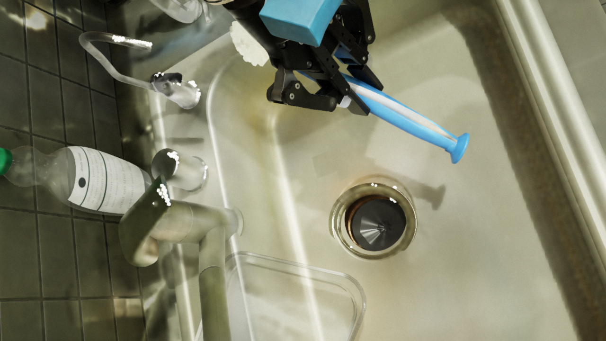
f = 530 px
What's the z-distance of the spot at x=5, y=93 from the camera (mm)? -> 621 mm
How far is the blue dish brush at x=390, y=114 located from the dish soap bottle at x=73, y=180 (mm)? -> 368 mm
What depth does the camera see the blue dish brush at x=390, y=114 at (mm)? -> 498 mm
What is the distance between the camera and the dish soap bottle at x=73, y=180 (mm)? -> 606 mm
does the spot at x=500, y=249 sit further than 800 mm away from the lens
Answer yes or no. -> no
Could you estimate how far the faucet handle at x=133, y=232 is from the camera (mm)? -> 484 mm
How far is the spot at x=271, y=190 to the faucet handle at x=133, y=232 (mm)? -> 290 mm
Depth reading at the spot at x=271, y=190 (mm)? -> 751 mm
